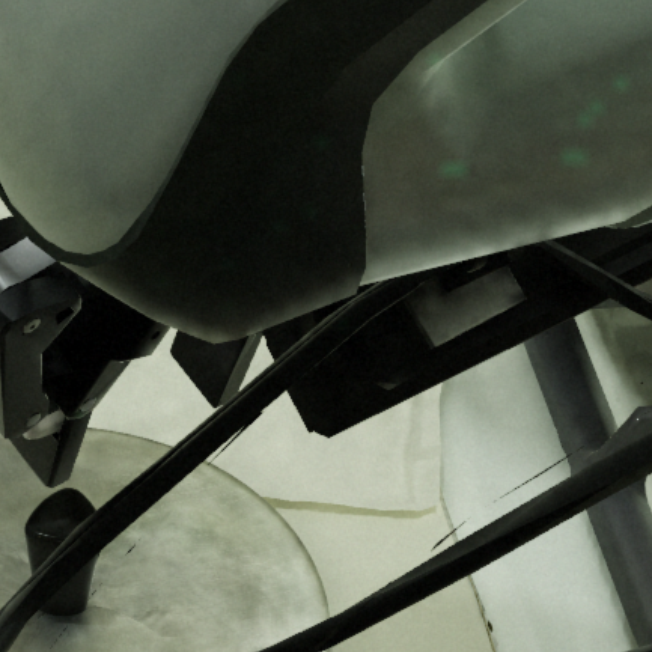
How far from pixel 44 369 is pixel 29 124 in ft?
0.833

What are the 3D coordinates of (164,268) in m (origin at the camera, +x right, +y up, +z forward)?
(-0.026, 0.009, 0.526)

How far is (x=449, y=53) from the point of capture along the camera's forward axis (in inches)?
19.30

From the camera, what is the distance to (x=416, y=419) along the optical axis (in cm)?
101.2

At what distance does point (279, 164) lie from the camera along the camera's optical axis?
1.645 feet

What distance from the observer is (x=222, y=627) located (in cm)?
90.5

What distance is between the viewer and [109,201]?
52.2cm

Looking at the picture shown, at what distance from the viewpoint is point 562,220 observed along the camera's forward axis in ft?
1.834

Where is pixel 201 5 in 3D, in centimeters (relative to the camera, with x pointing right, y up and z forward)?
(-1.9, 4.9, 49.5)

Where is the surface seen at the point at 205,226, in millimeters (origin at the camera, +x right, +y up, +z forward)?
(-19, 16, 514)

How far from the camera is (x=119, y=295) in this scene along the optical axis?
1.785ft

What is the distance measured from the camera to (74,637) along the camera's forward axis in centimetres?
89.5

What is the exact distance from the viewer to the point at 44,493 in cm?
93.7
